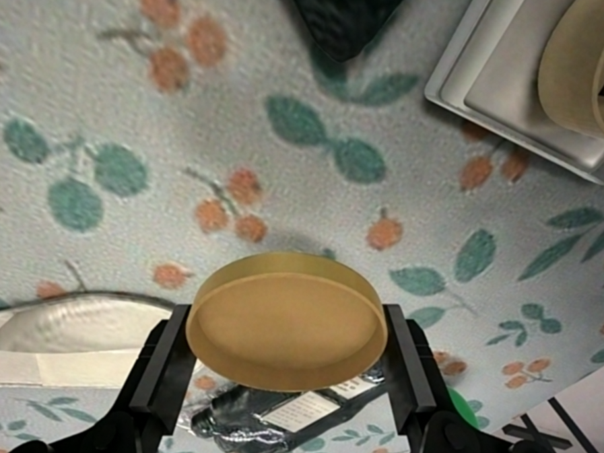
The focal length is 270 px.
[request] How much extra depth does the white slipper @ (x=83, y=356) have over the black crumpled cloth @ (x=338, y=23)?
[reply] by 12.2 centimetres
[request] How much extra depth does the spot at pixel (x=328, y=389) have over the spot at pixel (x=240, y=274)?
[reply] by 14.9 centimetres
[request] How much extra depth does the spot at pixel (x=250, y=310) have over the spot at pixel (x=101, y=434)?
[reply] by 3.4 centimetres
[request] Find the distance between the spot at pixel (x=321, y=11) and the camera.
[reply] Roughly 10.0 centimetres from the viewpoint.
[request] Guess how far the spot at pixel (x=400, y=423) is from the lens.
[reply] It's 8.9 centimetres away.
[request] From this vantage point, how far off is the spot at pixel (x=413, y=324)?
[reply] Roughly 10.4 centimetres.
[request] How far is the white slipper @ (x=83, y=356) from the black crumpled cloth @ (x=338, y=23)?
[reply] roughly 29.4 centimetres
